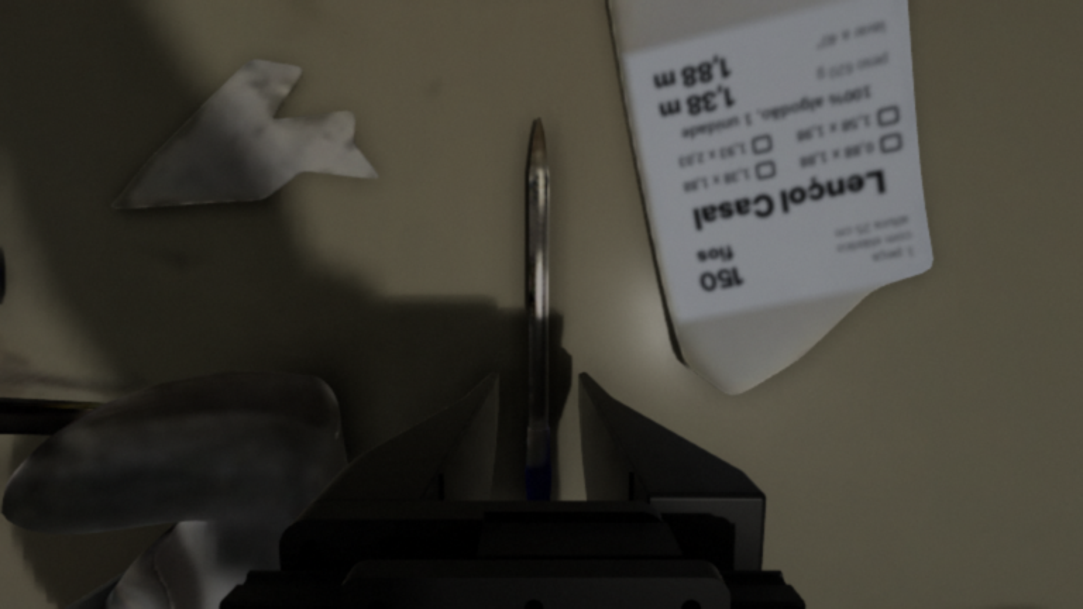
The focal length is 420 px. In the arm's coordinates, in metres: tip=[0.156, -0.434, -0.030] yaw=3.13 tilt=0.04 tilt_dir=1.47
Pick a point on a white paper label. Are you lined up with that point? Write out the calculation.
White paper label: pixel (828, 160)
Spot straight below the gripper: (538, 385)
Offset right in the picture: about 0.102 m
Offset up in the picture: about 0.081 m
Picture right, in the arm's axes = (cos(yaw), sin(yaw)) = (cos(3.13), sin(3.13)) = (-1.000, 0.012)
Picture up, in the arm's axes = (-sin(yaw), cos(yaw)) = (-0.012, -1.000)
Move = offset right * picture right + offset up * picture up = 0.102 * (-1.000, 0.012) + 0.081 * (-0.012, -1.000) = (-0.103, -0.080) m
New position = tip + move = (0.156, -0.434) + (-0.103, -0.080) = (0.053, -0.514) m
Distance to move = sqrt((-0.103)^2 + (-0.080)^2) = 0.130 m
Lined up (within 0.02 m)? 0.130 >= 0.02, so no
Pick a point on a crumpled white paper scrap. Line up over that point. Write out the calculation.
Crumpled white paper scrap: pixel (234, 133)
Spot straight below the gripper: (538, 385)
Offset right in the picture: about -0.105 m
Offset up in the picture: about 0.089 m
Picture right, in the arm's axes = (cos(yaw), sin(yaw)) = (cos(3.13), sin(3.13)) = (-1.000, 0.012)
Picture up, in the arm's axes = (-sin(yaw), cos(yaw)) = (-0.012, -1.000)
Move = offset right * picture right + offset up * picture up = -0.105 * (-1.000, 0.012) + 0.089 * (-0.012, -1.000) = (0.104, -0.090) m
New position = tip + move = (0.156, -0.434) + (0.104, -0.090) = (0.260, -0.524) m
Distance to move = sqrt(0.104^2 + (-0.090)^2) = 0.138 m
Lined up before the move (within 0.02 m)? 0.138 >= 0.02, so no
